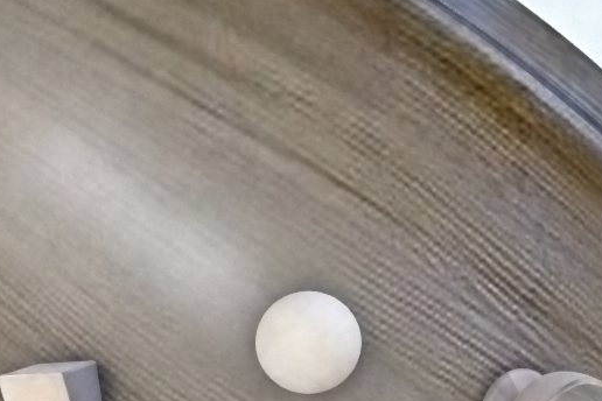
> What's the actual width across the ball (cm)?
4.1 centimetres
